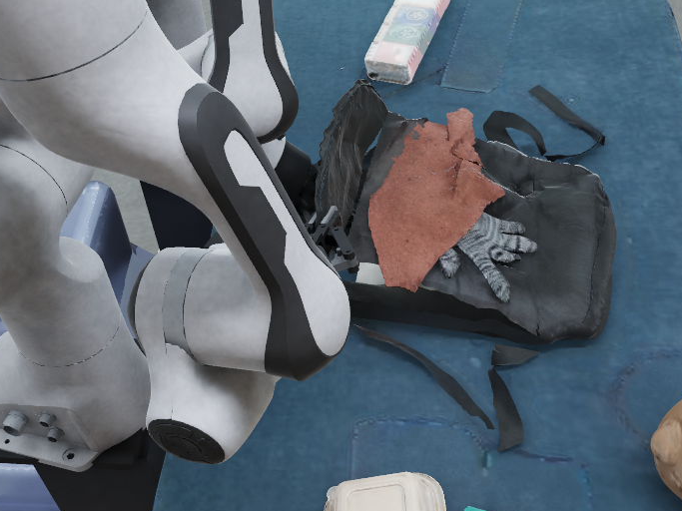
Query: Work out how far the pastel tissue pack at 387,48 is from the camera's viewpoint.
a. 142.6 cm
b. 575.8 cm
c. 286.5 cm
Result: a.
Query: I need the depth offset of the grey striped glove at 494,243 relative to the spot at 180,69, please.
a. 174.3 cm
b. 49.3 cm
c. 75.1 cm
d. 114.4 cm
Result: b.
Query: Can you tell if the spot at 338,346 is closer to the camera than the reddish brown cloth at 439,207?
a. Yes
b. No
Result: a.
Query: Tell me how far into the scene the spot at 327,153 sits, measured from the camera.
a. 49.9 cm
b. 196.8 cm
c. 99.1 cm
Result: c.
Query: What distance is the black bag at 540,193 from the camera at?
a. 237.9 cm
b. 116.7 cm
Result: b.
